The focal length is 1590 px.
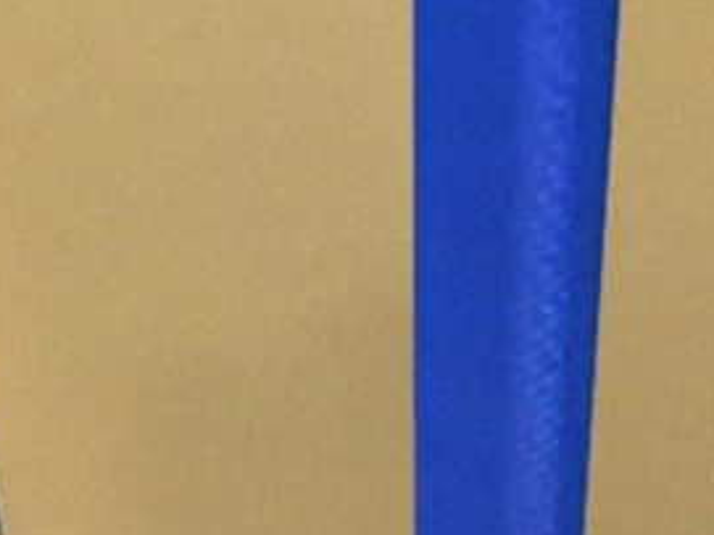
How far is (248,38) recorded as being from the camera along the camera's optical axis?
0.536 ft

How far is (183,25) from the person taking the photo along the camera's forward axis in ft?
0.532

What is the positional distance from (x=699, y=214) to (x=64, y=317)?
0.230 feet

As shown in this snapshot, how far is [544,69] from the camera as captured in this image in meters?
0.070

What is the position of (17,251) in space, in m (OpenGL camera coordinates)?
(-0.036, 0.002, -0.169)

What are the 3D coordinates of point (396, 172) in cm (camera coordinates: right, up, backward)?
(0.4, 1.0, -17.0)

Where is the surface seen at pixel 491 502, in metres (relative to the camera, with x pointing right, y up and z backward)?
(0.007, -0.012, -0.083)

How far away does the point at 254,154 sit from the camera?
6.60 inches

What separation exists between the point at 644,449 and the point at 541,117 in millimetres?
120

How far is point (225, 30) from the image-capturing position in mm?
163

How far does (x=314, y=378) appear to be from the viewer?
17.7cm

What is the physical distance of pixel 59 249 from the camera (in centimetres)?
16.9

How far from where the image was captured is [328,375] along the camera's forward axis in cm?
17.7

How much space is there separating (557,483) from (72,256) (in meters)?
0.096

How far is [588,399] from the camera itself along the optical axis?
0.273 ft
